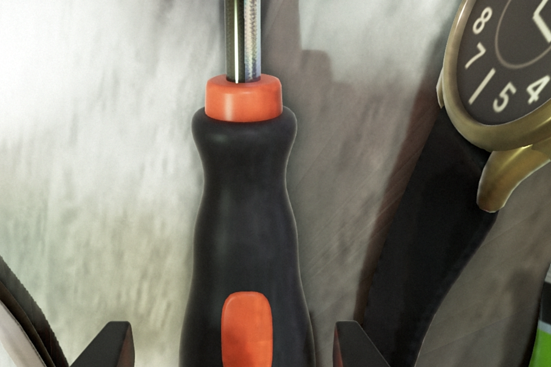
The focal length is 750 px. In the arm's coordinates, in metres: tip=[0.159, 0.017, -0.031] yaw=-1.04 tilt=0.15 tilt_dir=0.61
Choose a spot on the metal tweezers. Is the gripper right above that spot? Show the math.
Metal tweezers: at (5, 305)
Where the gripper would land: (235, 320)
Error right in the image ≈ -0.055 m
Error up in the image ≈ -0.012 m (measured in the arm's xy plane; from this camera angle, the point appears above the landing spot)
Image right, in the arm's axes = (cos(yaw), sin(yaw)) = (cos(-1.04), sin(-1.04)) = (0.506, -0.862)
Image up, in the arm's axes = (-sin(yaw), cos(yaw)) = (0.862, 0.506)
Move = error right · image right + error up · image up = -0.055 · (0.506, -0.862) + (-0.012) · (0.862, 0.506) = (-0.038, 0.041) m
Target = tip + move = (0.159, 0.017) + (-0.038, 0.041) = (0.121, 0.058) m
Length of the move = √((-0.038)² + 0.041²) = 0.056 m
Lined up (within 0.02 m)? 0.056 ≥ 0.02, so no
